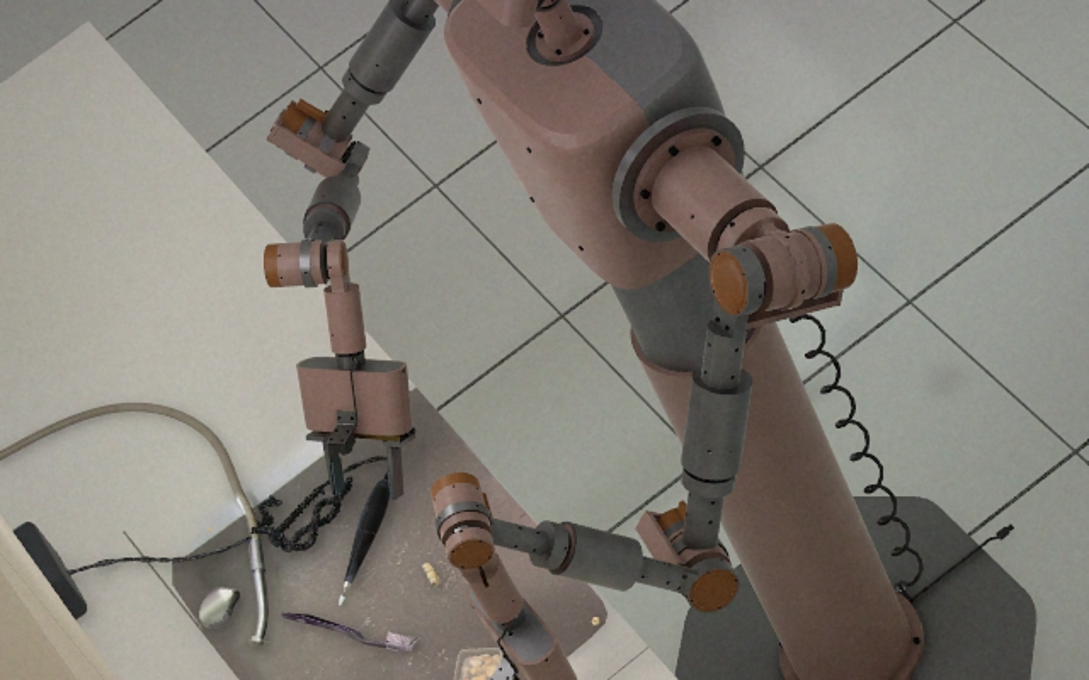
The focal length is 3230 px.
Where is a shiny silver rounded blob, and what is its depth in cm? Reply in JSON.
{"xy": [216, 606], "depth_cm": 403.0}
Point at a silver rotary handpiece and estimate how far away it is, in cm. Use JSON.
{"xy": [261, 604], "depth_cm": 402.2}
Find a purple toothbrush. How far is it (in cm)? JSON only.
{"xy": [397, 643], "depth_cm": 392.8}
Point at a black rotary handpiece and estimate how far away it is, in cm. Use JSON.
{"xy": [380, 498], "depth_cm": 404.4}
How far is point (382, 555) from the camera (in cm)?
402.4
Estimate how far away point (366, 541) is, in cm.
402.0
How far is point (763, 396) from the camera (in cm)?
405.4
